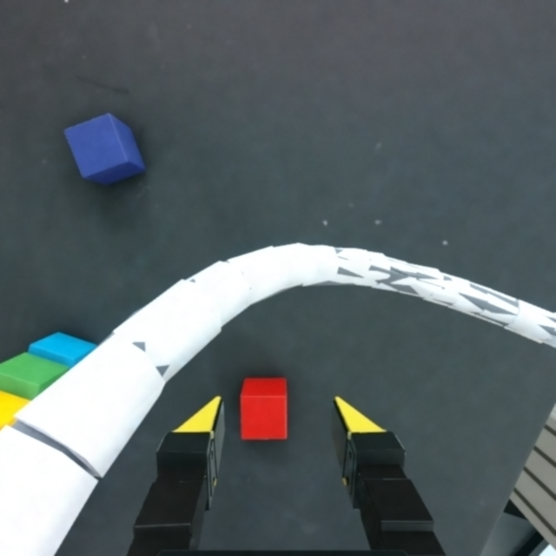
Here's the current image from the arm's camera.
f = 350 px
**Question:** Guess how far the red cube at (x=258, y=406) is from the lens. Measure in mm.
**Answer:** 230 millimetres.

**Question:** Camera distance of pixel (x=220, y=122), in mm?
**Answer:** 238 millimetres.

**Question:** Compute the depth of the blue-violet cube at (x=105, y=157) in camera coordinates. Measure in mm.
**Answer:** 212 millimetres.

**Question:** Give me the depth of pixel (x=135, y=10). Measure in mm.
**Answer:** 230 millimetres.

